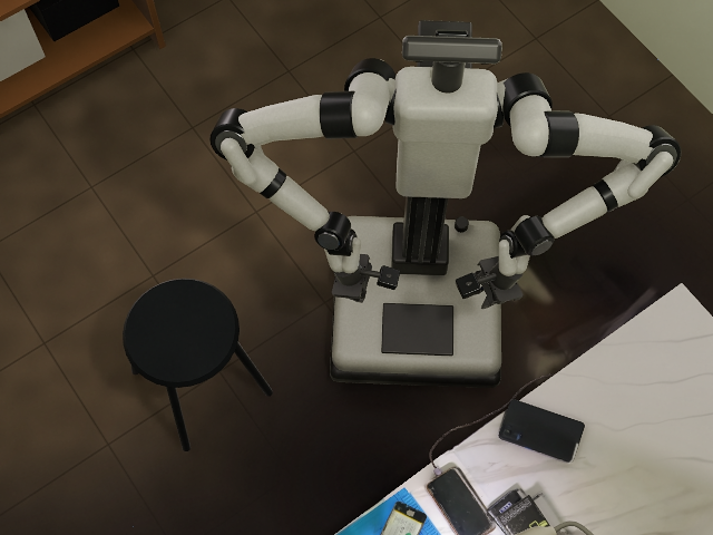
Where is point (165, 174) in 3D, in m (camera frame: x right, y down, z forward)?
(-0.610, -0.297, 3.483)

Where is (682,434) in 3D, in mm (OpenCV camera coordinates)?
(721, 369, 2415)

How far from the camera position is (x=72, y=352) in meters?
3.237

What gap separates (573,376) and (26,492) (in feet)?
5.209

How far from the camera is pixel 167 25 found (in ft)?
12.205

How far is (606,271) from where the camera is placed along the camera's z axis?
3.342 metres

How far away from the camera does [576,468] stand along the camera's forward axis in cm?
238.3

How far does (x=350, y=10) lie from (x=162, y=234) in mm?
1034

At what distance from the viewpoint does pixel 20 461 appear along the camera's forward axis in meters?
3.103

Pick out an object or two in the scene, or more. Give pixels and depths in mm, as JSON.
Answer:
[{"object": "small black rectangular pack", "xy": [492, 511], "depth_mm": 2328}, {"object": "blue silicone mat", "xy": [378, 516], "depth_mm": 2339}, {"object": "black phone", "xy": [447, 499], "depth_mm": 2344}]

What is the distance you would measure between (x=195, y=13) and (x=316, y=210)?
1.775m

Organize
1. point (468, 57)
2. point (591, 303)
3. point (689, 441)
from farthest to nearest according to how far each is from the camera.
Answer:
point (591, 303) → point (689, 441) → point (468, 57)

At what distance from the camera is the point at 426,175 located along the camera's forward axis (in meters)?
2.351

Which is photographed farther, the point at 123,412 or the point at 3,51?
the point at 3,51

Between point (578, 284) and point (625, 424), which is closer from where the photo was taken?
point (625, 424)

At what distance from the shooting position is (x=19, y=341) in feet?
10.669

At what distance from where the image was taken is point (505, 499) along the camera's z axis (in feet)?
7.666

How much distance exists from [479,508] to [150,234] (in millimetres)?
1524
